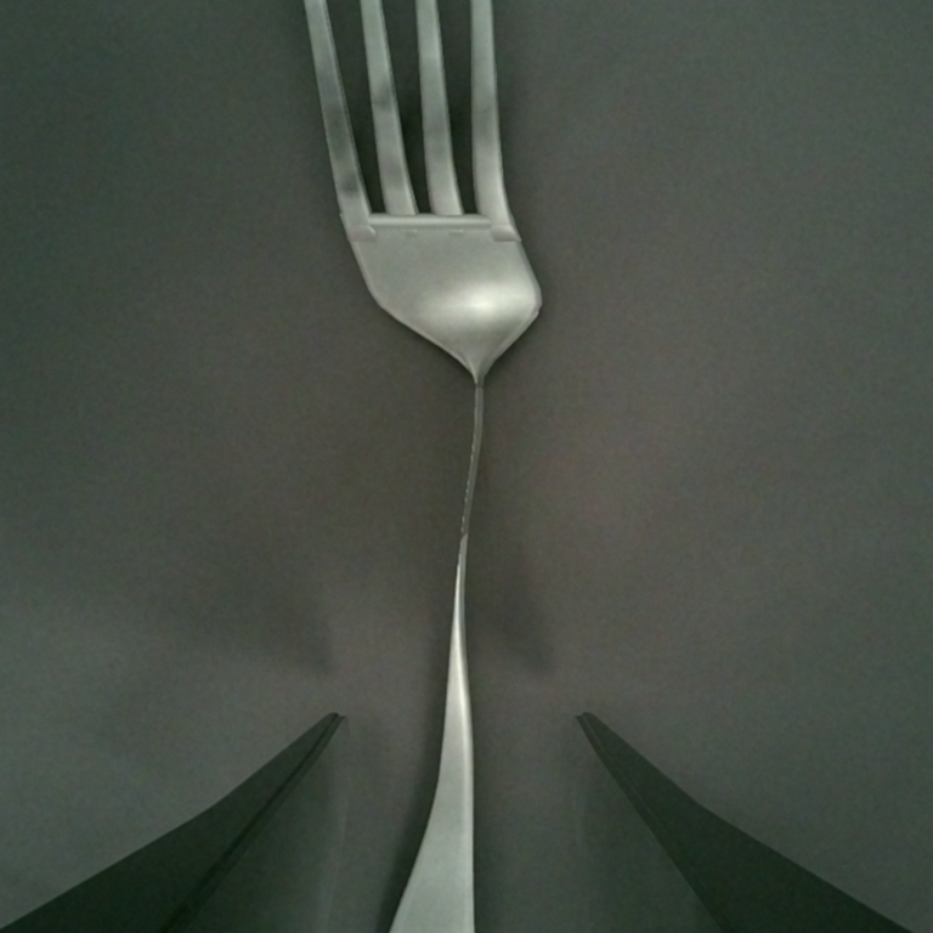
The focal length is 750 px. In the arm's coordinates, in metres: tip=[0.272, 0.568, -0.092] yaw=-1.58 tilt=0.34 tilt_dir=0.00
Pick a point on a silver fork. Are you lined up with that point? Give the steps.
Silver fork: at (486, 266)
Spot straight below the gripper: (460, 710)
Gap right in the image ~ 0.003 m
Gap up in the image ~ 0.066 m
Image right, in the arm's axes = (cos(yaw), sin(yaw)) = (cos(-1.58), sin(-1.58)) = (-0.009, -1.000)
Image up, in the arm's axes = (-sin(yaw), cos(yaw)) = (1.000, -0.009)
Move = gap right * image right + gap up * image up = 0.003 * (-0.009, -1.000) + 0.066 * (1.000, -0.009) = (0.066, -0.004) m
New position = tip + move = (0.272, 0.568) + (0.066, -0.004) = (0.338, 0.564) m
Distance to move = sqrt(0.066**2 + (-0.004)**2) = 0.066 m
Lined up (within 0.02 m)? 0.066 >= 0.02, so no
